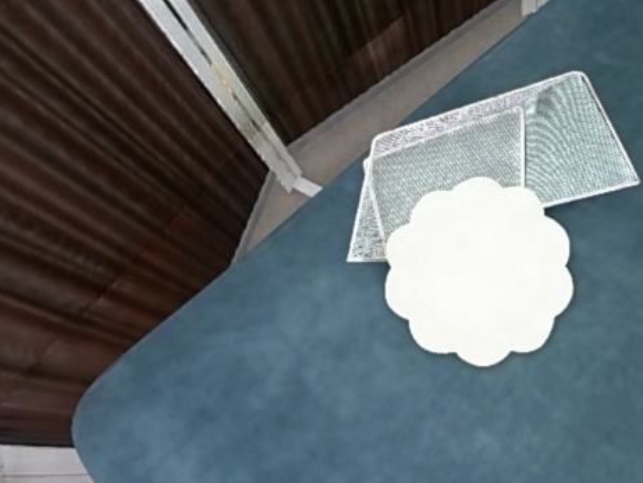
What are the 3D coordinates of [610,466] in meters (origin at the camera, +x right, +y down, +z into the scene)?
(0.242, 0.189, 0.594)

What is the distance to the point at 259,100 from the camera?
4.166ft

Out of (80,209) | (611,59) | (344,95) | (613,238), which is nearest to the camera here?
(613,238)

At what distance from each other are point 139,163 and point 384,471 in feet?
1.93

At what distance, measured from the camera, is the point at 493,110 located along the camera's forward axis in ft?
2.27

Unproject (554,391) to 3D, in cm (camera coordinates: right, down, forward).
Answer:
(20.3, 13.1, 62.1)

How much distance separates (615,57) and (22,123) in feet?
2.06

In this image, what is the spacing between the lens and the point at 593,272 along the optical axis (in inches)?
25.25

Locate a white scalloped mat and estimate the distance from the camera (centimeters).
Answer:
(501, 248), 66.4 centimeters

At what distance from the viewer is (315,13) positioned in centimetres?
115.8

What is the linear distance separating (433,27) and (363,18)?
207 mm

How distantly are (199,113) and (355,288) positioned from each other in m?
0.55

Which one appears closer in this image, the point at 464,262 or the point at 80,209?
the point at 464,262

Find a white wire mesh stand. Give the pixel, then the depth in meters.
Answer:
(461, 125), 0.708 meters

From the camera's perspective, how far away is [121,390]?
2.352ft

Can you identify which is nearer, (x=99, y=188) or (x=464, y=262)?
(x=464, y=262)

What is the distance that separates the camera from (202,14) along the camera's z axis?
3.381 ft

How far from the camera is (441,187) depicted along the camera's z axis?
697 millimetres

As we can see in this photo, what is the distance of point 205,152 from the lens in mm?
1189
